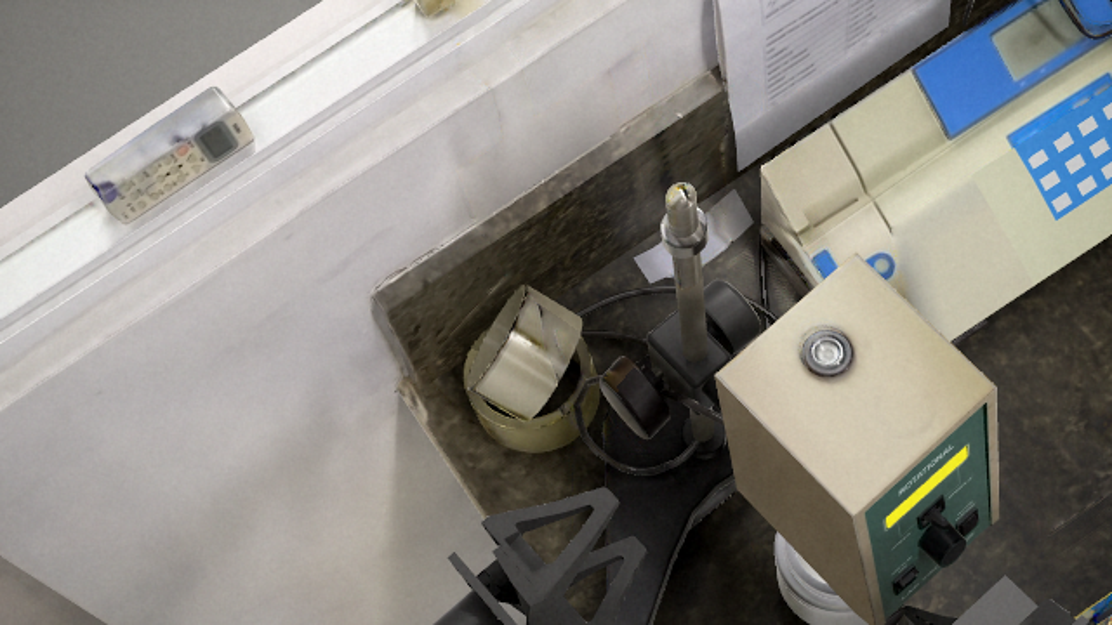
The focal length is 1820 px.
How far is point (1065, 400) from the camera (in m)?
1.32
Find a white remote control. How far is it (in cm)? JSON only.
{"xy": [132, 183], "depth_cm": 104.9}
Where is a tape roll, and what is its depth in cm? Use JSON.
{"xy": [541, 341], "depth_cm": 126.6}
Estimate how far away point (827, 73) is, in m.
1.35
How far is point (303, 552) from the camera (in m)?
1.56
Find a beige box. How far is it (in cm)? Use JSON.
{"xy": [820, 414], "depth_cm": 93.9}
